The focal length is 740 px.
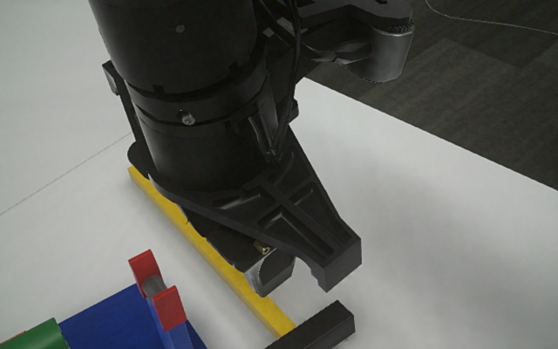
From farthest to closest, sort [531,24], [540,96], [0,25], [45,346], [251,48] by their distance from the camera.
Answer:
[531,24]
[540,96]
[0,25]
[45,346]
[251,48]

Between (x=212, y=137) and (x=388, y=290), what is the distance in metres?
0.252

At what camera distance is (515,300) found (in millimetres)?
478

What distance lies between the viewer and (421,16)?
84.99 inches

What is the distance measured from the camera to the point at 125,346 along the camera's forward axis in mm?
473

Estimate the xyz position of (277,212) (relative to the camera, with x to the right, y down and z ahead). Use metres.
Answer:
(-0.001, 0.016, 0.303)

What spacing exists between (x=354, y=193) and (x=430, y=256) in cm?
8.4

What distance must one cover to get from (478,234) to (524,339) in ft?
0.298

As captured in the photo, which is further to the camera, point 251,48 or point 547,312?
point 547,312

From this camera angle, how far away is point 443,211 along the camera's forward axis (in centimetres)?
54.4

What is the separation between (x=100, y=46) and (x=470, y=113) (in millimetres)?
1214

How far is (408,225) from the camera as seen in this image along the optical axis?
538 millimetres

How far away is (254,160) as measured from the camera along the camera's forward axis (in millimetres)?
305

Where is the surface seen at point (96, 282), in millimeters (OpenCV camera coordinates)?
(-132, 78, 532)

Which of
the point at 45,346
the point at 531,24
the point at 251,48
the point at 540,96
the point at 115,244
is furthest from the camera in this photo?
the point at 531,24

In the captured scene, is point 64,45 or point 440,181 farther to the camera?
point 64,45

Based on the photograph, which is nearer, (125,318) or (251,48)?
(251,48)

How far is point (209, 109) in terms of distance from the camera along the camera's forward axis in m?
0.272

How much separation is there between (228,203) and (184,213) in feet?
0.274

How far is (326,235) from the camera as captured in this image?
11.40 inches

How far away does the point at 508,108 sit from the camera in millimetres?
1797

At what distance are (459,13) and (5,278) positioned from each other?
6.032ft

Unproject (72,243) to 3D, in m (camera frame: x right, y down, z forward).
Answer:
(-0.158, 0.053, 0.564)
